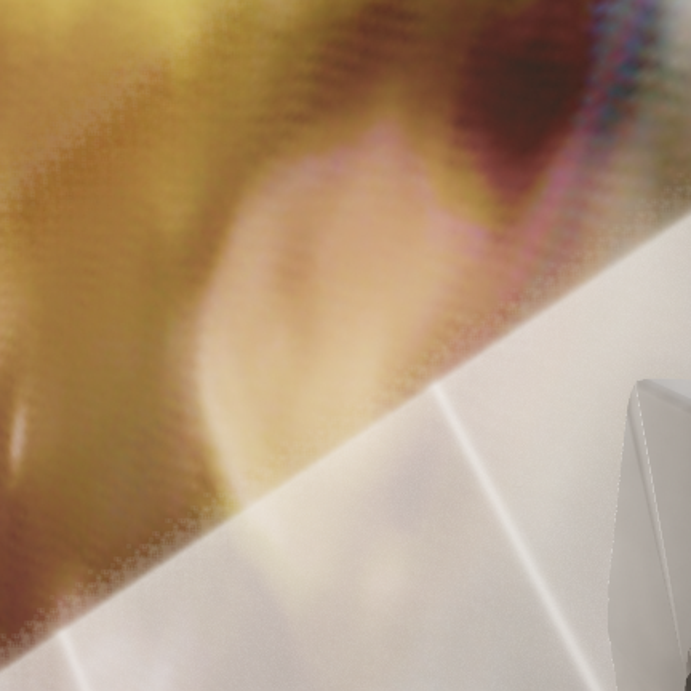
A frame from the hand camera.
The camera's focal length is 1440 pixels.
Determine the left-right offset of the spot at pixel (87, 120) from the fingertips.
A: 0.04 meters left
B: 0.04 meters right

A

From the tips of the fingers, how far forward along the approach axis is the spot at pixel (250, 675)?
A: 0.03 meters
B: 0.12 meters
C: 0.01 meters
D: 0.06 meters

B

fingers to the spot at pixel (309, 539) how far
A: 0.26 meters
B: 0.09 meters
C: 0.15 meters

C

How far is the spot at pixel (87, 120) beyond where the jaws currently end, along the gripper axis?
A: 0.29 meters
B: 0.18 meters

B

